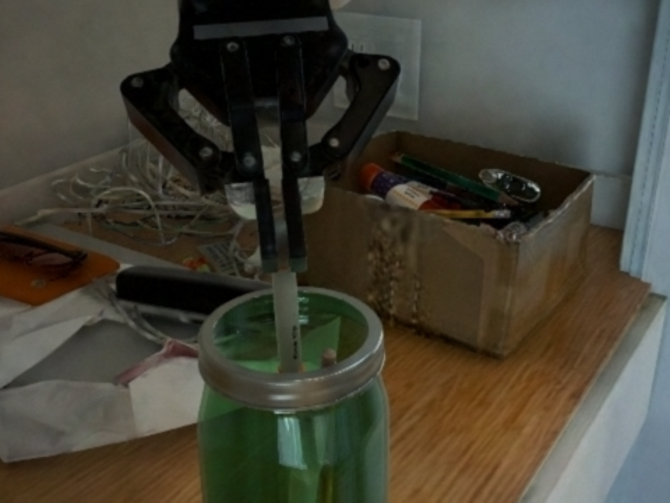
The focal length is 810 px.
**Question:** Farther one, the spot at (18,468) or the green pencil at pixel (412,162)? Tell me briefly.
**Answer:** It would be the green pencil at pixel (412,162).

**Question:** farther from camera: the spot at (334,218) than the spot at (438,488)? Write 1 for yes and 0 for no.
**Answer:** 1

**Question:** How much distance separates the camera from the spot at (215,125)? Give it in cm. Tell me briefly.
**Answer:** The spot at (215,125) sits about 106.5 centimeters away.

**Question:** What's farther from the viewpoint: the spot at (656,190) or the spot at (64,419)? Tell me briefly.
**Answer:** Looks like the spot at (656,190).

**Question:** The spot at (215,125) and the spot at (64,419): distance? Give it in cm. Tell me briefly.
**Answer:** That's roughly 59.1 centimeters.

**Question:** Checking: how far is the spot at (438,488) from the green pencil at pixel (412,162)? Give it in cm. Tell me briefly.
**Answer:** That's roughly 40.0 centimeters.

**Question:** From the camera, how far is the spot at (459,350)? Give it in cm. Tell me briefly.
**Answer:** 67.6 centimeters.

